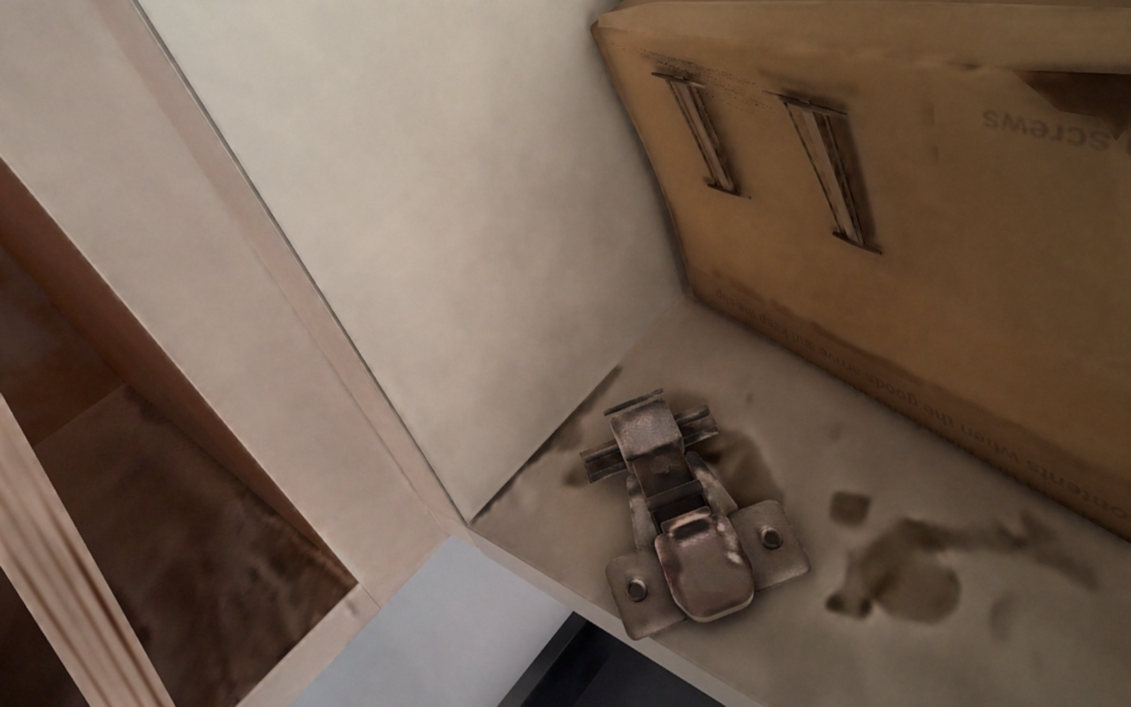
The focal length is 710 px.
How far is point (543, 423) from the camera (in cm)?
29.6
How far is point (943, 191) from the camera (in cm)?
17.2
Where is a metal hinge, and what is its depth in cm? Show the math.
Pixel: (677, 564)
Opposite edges: (642, 405), (725, 615)
Size in pixels = √((725 - 642)² + (615 - 405)²) = 226 px
Real size ≈ 7.6 cm
Depth = focal length × real size / size in pixels = 710 × 7.6 / 226 = 23.9 cm
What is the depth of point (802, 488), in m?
0.244
